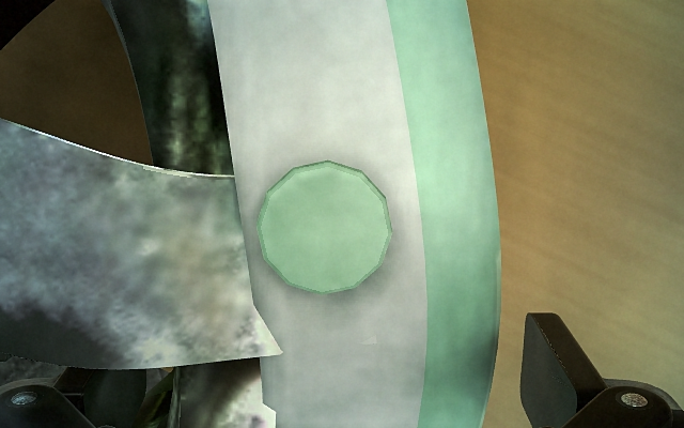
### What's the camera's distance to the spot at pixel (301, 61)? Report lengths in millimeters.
approx. 139 millimeters

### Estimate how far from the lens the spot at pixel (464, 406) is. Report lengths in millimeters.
approx. 164 millimeters

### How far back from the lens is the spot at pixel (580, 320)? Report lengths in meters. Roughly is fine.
approx. 0.24 meters

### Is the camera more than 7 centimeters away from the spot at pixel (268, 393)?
yes

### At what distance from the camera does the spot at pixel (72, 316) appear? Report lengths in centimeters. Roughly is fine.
approx. 13 centimeters

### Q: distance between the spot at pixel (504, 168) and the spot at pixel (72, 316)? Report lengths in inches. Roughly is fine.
approx. 6 inches

